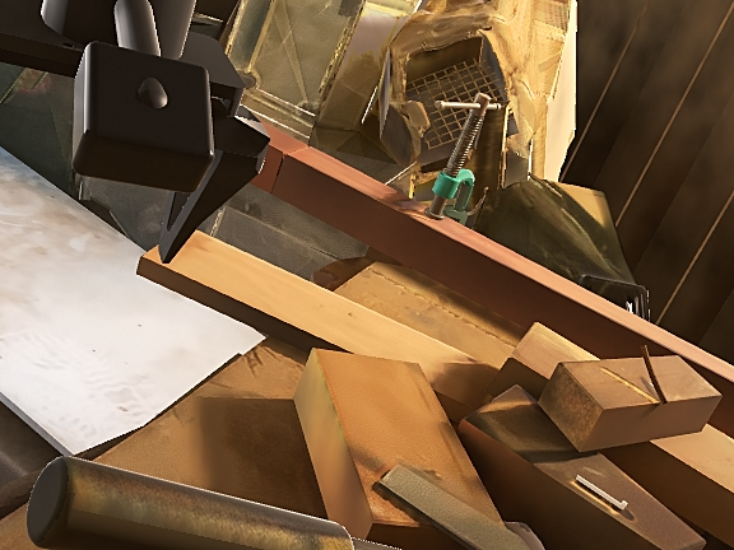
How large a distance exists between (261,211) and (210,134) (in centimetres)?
160.3

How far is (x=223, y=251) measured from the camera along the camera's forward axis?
690 mm

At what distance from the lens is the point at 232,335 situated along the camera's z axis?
71.52 inches

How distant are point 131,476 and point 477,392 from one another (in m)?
0.359

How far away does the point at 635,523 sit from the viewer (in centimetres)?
50.6

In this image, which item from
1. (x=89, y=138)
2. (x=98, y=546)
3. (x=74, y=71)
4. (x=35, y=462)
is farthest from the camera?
(x=35, y=462)

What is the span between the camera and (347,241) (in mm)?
1834

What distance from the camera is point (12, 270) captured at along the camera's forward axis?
1.729 m

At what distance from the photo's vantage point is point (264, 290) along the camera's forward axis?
65.8cm

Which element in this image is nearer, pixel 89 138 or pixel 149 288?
pixel 89 138

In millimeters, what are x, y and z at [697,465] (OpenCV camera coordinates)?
(218, 126, 587)

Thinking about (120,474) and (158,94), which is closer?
(158,94)

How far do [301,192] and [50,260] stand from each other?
44.16 inches

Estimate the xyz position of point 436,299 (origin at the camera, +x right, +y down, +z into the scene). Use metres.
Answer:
(0.062, 0.022, 0.788)

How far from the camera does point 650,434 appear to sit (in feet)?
1.915

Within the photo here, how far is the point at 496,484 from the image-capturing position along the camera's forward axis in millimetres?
537

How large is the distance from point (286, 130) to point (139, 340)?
50.8 centimetres

